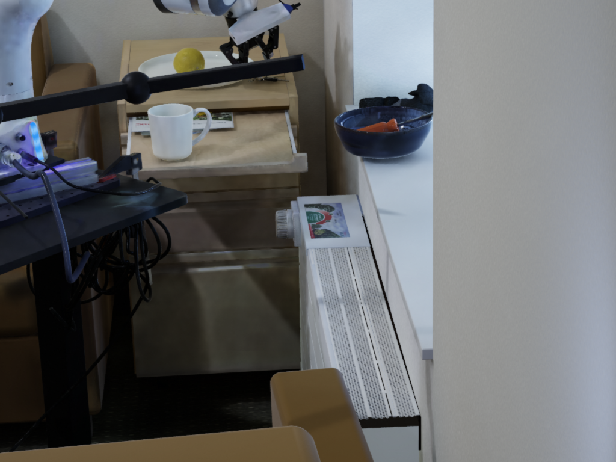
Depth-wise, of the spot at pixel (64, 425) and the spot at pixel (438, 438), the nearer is the spot at pixel (438, 438).
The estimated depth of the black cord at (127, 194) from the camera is 3.36 m.
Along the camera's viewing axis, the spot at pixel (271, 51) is 4.11 m out.
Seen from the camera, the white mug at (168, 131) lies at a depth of 3.72 m.
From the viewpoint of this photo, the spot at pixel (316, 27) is 4.60 m away.
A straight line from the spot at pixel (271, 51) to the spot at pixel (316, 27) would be 0.51 m long.
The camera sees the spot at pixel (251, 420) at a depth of 4.21 m.
